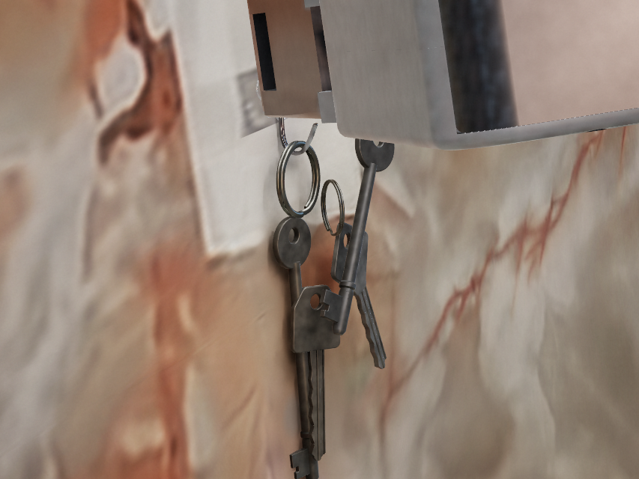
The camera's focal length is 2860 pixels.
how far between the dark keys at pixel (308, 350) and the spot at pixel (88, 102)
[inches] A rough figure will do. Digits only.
6
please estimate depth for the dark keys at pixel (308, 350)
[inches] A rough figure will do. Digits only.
40
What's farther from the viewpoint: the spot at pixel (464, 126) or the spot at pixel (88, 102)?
spot at pixel (88, 102)
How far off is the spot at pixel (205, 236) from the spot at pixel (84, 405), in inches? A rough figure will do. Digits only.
3
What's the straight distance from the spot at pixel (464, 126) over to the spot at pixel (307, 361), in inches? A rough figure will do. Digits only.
19
